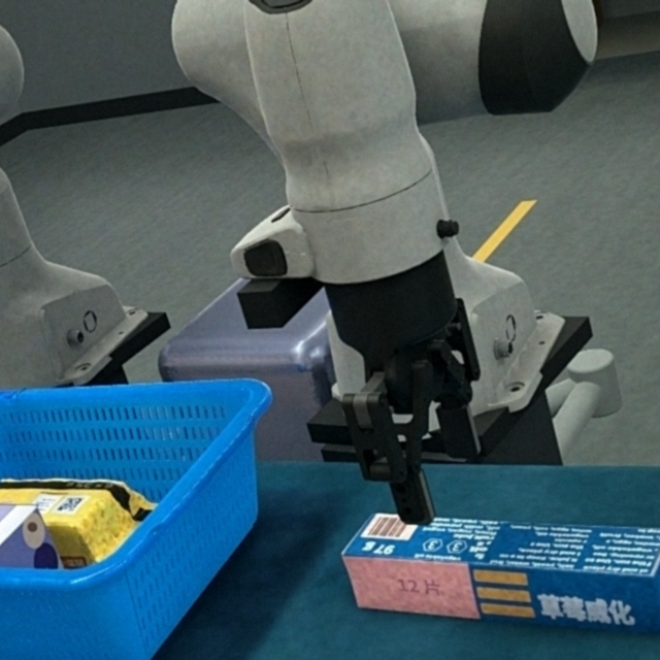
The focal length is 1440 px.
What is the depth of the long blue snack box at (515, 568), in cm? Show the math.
True size ~ 6.4 cm
Endpoints: (512, 621), (518, 522)
Size in pixels = sqrt((518 - 512)**2 + (621 - 522)**2) = 99 px
Distance = focal length * true size / size in pixels = 1440 * 6.4 / 99 = 93.1 cm
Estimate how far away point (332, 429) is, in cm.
121.1
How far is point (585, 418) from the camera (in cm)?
150.9
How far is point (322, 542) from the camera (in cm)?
107.5
